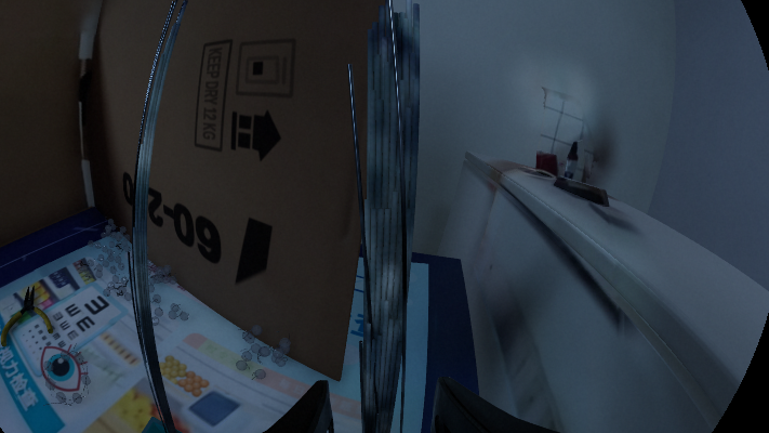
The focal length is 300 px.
Distance from the claw tips to the spot at pixel <419, 380> is estimated at 28.4cm.
The straight-line distance between the gripper tips and the spot at pixel <357, 353> is 29.2cm.
Measured at the fingertips, my distance to the spot at pixel <265, 38> is 26.3cm.
